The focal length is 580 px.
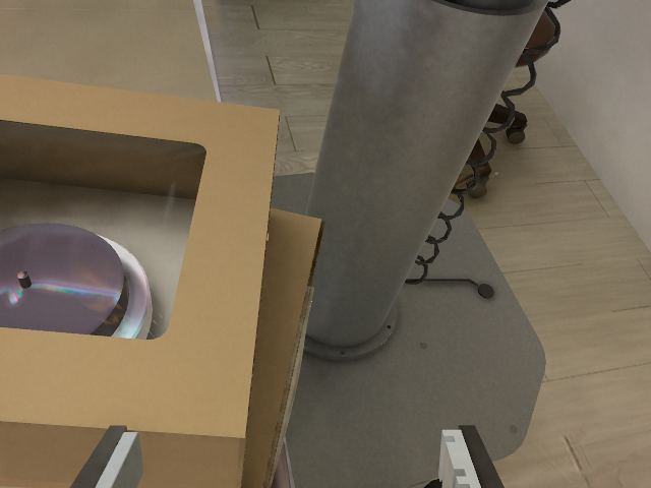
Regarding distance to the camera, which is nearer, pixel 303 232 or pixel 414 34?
pixel 303 232

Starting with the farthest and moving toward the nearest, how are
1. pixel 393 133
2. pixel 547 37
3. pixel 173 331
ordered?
pixel 547 37 → pixel 393 133 → pixel 173 331

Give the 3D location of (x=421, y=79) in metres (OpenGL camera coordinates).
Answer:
(0.081, 0.138, -0.484)

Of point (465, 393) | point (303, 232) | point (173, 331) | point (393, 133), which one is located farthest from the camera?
point (465, 393)

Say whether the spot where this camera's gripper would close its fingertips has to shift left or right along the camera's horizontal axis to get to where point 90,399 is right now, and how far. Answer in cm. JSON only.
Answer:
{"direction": "left", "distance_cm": 6.3}

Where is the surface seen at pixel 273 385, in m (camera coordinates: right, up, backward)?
(-0.024, -0.064, -0.260)

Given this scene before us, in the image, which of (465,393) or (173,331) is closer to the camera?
(173,331)

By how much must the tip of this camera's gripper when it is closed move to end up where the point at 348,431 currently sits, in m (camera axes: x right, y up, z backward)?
(0.039, -0.212, -0.664)

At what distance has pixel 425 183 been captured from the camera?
1.914ft

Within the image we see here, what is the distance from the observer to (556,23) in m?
0.571

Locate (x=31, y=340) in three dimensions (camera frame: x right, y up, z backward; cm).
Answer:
(-9.3, -3.0, -18.1)

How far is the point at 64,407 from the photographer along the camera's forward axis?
170 millimetres

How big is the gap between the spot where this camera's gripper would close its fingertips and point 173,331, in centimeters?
8.0

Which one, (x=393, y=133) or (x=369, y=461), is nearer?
(x=393, y=133)

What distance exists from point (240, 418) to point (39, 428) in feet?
0.191

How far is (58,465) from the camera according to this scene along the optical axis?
19.3 centimetres

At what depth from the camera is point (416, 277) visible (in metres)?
0.973

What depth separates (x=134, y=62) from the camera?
1.820ft

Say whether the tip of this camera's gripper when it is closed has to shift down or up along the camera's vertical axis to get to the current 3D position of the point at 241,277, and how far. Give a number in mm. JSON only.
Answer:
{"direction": "up", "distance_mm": 33}

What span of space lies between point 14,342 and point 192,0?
54.4 centimetres

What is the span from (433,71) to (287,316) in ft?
0.930

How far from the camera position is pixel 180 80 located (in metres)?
0.552

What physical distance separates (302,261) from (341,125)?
29.9cm

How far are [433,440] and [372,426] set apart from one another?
0.289 ft

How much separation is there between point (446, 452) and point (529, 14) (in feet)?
1.386

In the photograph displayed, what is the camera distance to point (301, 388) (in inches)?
32.11

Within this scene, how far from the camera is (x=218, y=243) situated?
0.216m
